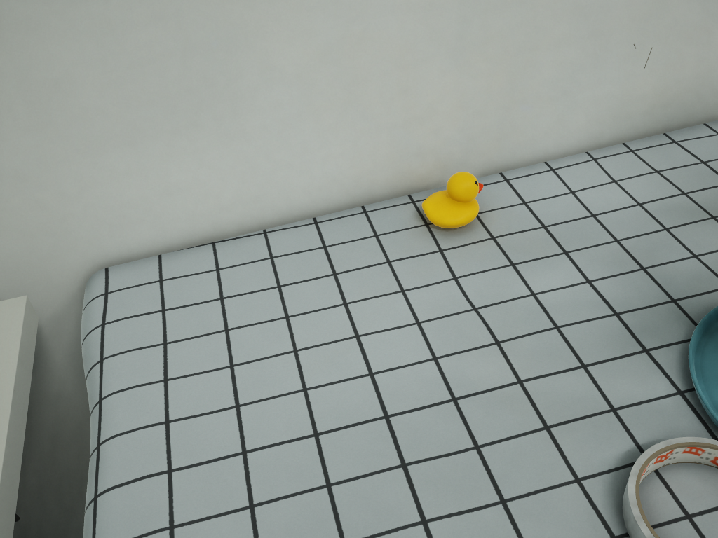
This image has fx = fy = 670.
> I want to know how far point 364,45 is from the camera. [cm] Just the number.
54.5
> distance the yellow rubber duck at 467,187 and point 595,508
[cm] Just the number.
28.8
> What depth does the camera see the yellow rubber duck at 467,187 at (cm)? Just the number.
58.0
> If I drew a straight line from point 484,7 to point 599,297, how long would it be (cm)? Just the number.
25.4
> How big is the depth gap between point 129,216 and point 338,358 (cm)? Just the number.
8.5
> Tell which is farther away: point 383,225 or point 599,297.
point 383,225
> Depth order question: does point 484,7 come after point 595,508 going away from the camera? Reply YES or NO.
YES.
